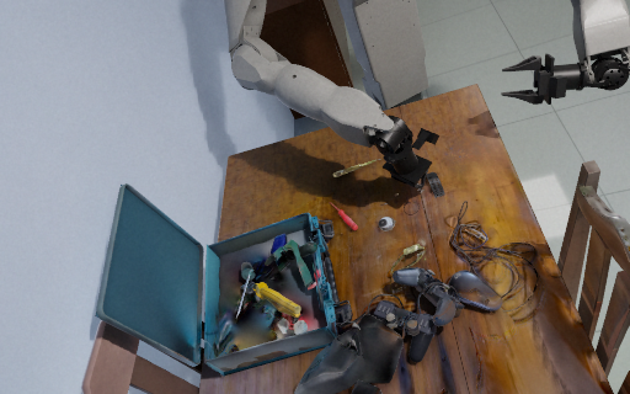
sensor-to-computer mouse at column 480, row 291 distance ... 94.2 centimetres
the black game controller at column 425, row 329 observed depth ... 92.3 centimetres
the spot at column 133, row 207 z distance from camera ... 101.5 centimetres
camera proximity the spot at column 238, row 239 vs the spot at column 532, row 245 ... The spot at column 532, row 245
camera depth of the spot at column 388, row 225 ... 114.9 centimetres
